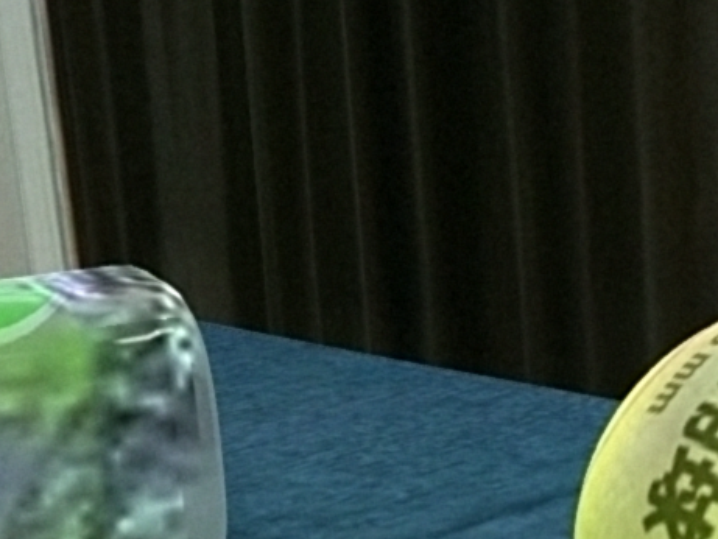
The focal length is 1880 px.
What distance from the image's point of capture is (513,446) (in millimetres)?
408

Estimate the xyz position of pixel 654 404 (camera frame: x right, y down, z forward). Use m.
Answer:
(0.035, 0.016, 0.221)

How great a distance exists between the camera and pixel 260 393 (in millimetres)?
472

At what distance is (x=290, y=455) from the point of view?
1.357ft

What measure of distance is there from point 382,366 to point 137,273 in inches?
6.37

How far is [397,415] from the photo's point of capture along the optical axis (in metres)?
0.441

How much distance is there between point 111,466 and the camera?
31.0 centimetres

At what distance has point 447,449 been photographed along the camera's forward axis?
410 millimetres

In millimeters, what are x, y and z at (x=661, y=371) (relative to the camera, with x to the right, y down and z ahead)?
(37, 12, 227)

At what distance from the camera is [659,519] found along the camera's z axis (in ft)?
0.692

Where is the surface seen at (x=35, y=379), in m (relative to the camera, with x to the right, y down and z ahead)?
(-0.053, 0.018, 0.307)

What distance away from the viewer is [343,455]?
0.411 m

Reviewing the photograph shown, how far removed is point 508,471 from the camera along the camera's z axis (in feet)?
1.280
